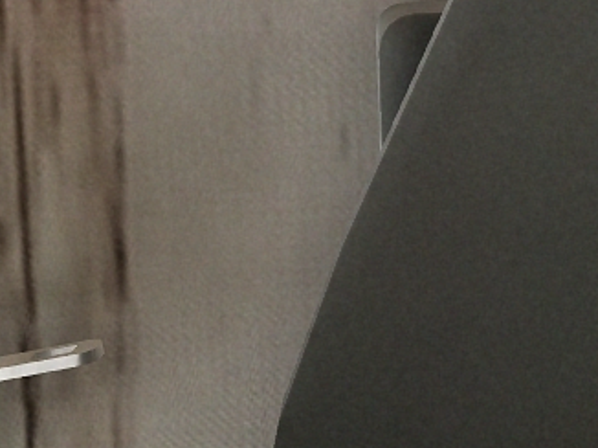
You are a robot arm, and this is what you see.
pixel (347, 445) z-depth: 10.5 cm
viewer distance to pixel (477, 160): 10.1 cm
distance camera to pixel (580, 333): 10.3 cm
